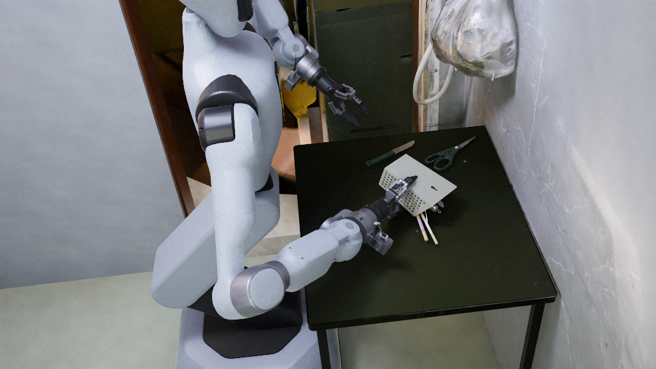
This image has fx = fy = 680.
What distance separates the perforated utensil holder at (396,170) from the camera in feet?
Approx. 5.9 feet
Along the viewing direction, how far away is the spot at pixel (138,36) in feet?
Approx. 7.0 feet
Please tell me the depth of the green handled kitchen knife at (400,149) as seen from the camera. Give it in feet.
Approx. 6.7 feet
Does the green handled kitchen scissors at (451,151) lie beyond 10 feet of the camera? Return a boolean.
False
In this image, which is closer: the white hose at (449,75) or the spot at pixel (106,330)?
The white hose at (449,75)
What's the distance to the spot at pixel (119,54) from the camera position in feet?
Approx. 6.9 feet
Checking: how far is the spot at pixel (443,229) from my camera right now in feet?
Approx. 5.9 feet
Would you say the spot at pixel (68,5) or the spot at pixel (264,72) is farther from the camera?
The spot at pixel (68,5)
